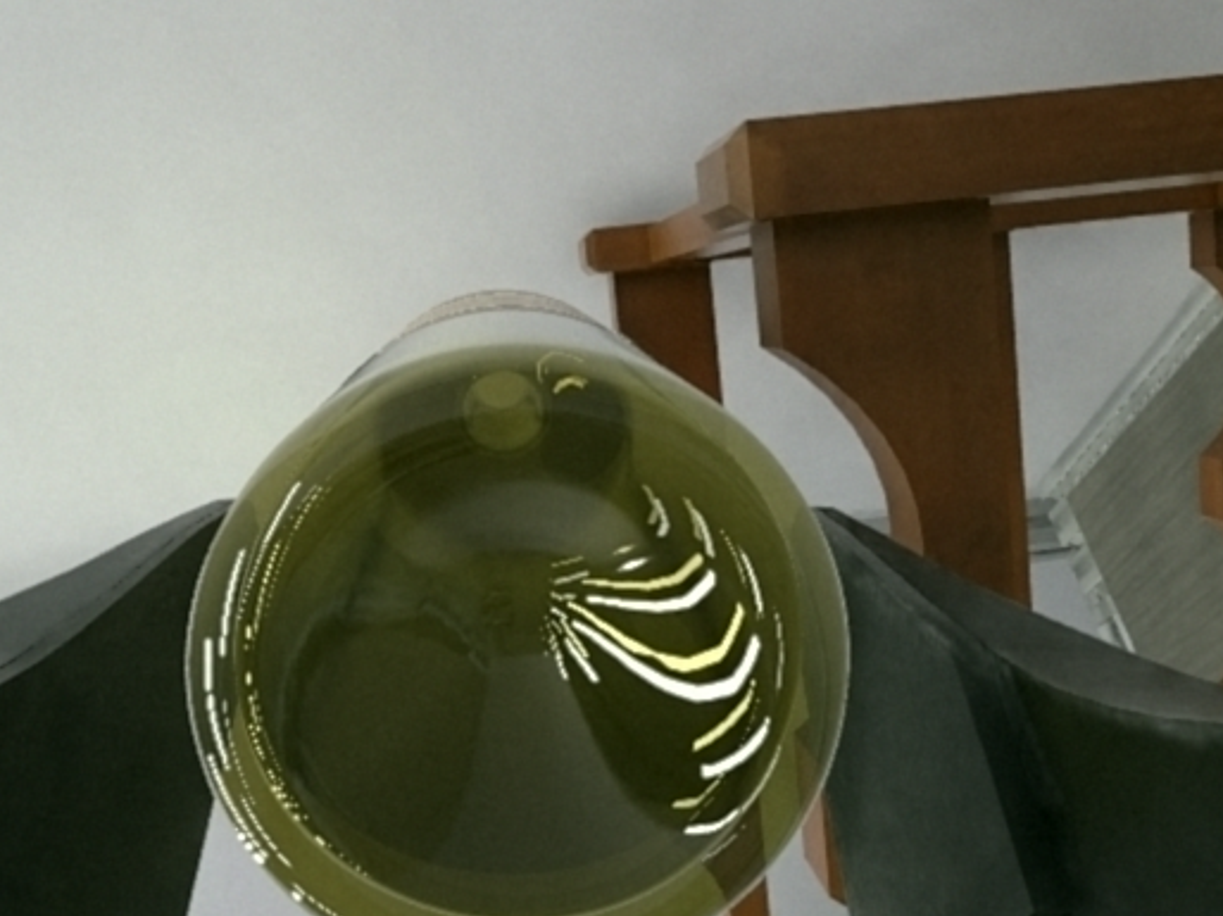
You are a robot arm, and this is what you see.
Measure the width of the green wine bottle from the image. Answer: 69 mm.
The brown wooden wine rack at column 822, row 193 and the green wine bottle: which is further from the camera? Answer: The brown wooden wine rack.
